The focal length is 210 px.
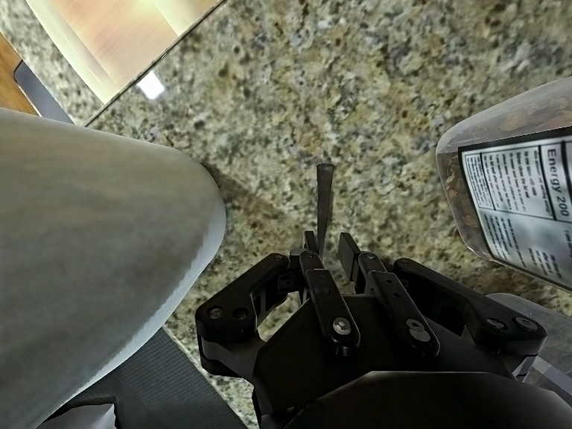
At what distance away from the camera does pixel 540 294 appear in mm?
203

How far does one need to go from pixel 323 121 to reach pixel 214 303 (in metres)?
0.170

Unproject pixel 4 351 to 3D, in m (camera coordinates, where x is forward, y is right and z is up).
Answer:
(0.050, -0.069, -0.033)

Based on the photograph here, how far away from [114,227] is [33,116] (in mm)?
61

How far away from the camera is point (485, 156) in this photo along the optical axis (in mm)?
132

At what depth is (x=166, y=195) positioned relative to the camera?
11.9 cm

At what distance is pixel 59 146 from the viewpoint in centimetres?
7.9

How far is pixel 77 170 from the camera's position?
0.078 metres

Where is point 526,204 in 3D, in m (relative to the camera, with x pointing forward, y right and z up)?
(0.119, 0.139, 0.006)

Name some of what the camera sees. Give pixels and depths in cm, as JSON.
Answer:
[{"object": "metal spoon", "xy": [322, 201], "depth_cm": 19.4}]

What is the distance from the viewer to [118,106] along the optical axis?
19.4 centimetres

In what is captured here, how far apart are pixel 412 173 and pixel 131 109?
27.0 centimetres

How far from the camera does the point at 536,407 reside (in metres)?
0.033

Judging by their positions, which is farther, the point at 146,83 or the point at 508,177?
the point at 146,83

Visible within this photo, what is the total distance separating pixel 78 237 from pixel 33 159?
0.029 meters

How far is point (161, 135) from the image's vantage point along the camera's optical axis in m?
0.197

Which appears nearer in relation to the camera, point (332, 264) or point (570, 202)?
point (570, 202)

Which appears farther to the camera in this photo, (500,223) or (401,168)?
(401,168)
